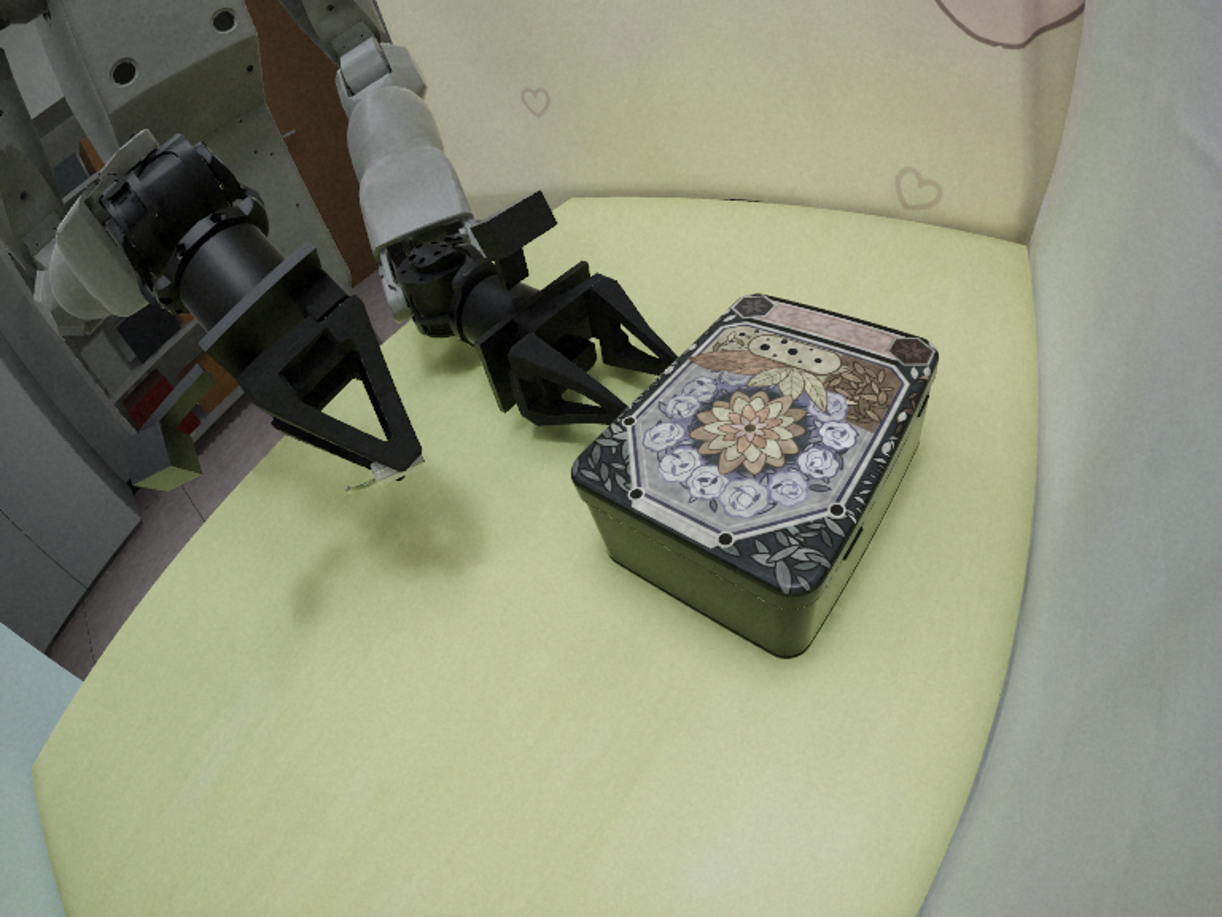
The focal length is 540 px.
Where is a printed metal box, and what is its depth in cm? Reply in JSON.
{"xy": [774, 484], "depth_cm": 21.4}
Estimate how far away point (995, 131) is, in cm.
35.1
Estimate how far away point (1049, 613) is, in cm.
17.3
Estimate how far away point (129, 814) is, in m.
0.218
